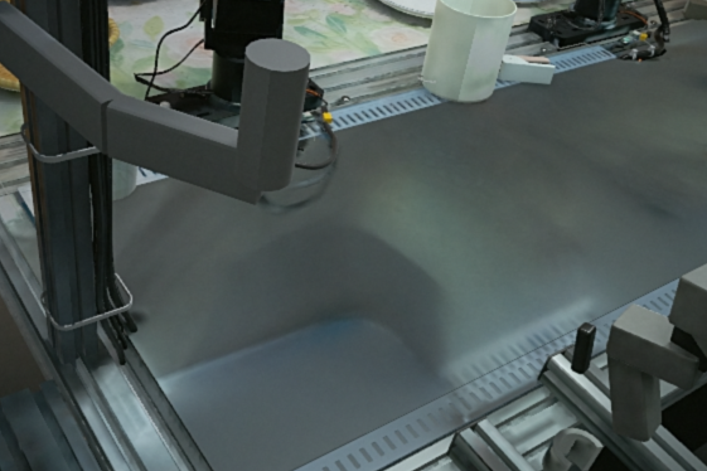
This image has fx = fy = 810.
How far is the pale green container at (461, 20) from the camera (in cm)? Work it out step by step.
True size ≈ 9.0 cm
Edge pixels: (430, 35), (503, 53)
Size in pixels = √((503 - 430)² + (53 - 35)²) = 75 px
Distance = focal length × true size / size in pixels = 810 × 9.0 / 75 = 97.2 cm
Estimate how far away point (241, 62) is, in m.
0.853
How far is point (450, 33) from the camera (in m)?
0.947
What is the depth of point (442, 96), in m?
0.994
